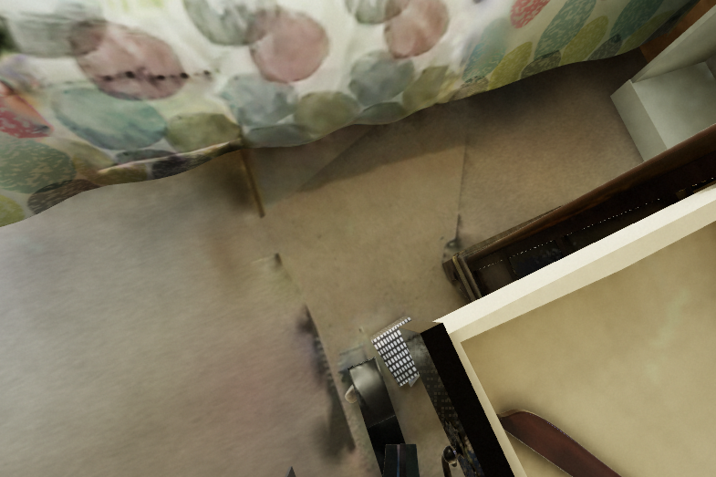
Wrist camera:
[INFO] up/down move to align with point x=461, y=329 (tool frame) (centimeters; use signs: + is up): +6
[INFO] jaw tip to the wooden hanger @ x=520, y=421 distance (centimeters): 11
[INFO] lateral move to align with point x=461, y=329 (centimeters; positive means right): +3
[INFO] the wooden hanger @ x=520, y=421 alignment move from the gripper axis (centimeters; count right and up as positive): +8, -1
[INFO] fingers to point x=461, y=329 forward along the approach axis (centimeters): 2
